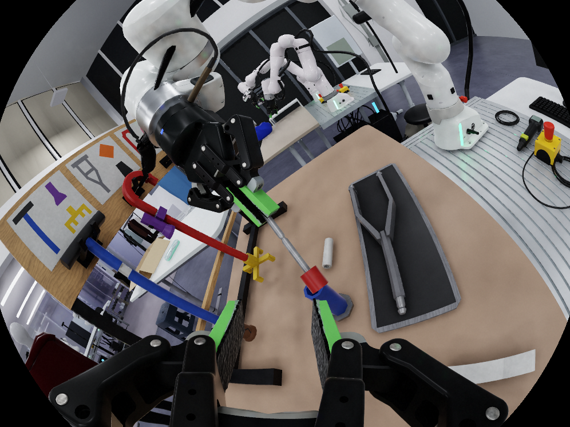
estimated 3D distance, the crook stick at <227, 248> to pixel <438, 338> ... 39 cm
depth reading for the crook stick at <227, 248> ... 41 cm
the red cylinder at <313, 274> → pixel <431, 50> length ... 53 cm
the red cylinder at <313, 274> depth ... 19 cm
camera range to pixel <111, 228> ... 26 cm
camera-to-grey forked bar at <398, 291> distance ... 24 cm
